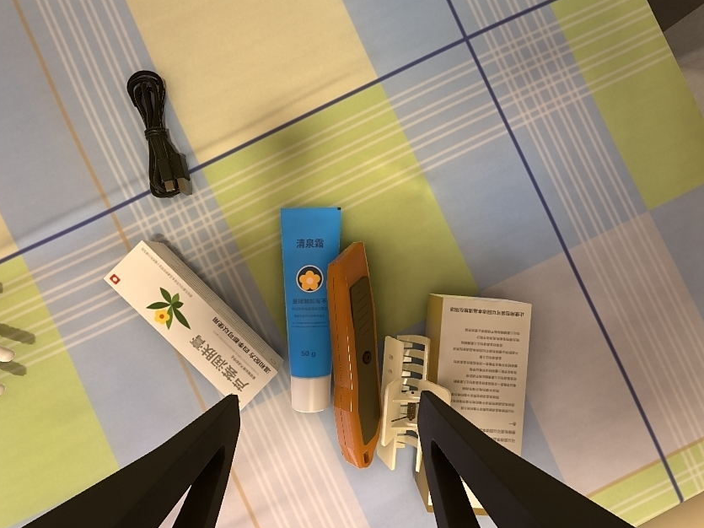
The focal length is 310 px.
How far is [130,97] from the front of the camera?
0.22 meters

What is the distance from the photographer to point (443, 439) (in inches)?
3.31

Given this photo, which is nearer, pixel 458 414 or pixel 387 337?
pixel 458 414

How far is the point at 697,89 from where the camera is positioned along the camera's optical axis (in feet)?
1.64

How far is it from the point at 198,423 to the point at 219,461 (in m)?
0.02

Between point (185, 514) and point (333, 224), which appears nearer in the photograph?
point (185, 514)

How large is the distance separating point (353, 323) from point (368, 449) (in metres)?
0.09

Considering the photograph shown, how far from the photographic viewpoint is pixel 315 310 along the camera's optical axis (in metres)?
0.22

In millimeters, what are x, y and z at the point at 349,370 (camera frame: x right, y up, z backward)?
(-2, -69, -205)

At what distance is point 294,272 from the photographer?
0.22m

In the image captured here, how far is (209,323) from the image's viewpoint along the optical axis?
0.20 m

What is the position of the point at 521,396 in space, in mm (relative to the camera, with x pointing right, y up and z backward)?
(112, -87, -213)

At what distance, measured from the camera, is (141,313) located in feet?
0.66

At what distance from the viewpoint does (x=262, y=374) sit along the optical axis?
0.21m

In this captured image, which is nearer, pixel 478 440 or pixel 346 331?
pixel 478 440

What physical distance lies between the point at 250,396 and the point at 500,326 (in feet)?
0.56

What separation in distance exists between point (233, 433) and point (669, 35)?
2.444ft
